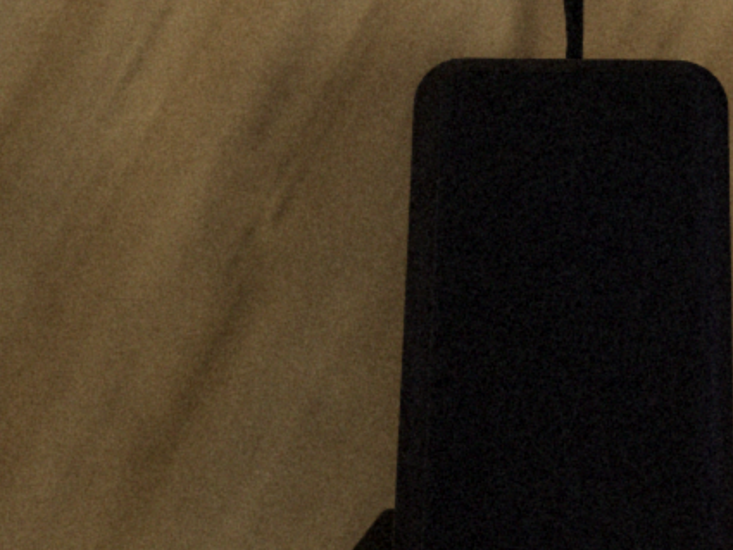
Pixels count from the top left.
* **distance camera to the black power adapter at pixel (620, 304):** 0.12 metres.
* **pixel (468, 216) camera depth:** 0.12 metres.
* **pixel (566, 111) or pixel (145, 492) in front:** Pixel (566, 111).
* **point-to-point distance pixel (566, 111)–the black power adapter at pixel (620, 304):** 0.02 metres.
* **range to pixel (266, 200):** 0.19 metres.
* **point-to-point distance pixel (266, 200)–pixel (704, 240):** 0.09 metres.
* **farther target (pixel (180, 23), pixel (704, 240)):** Pixel (180, 23).
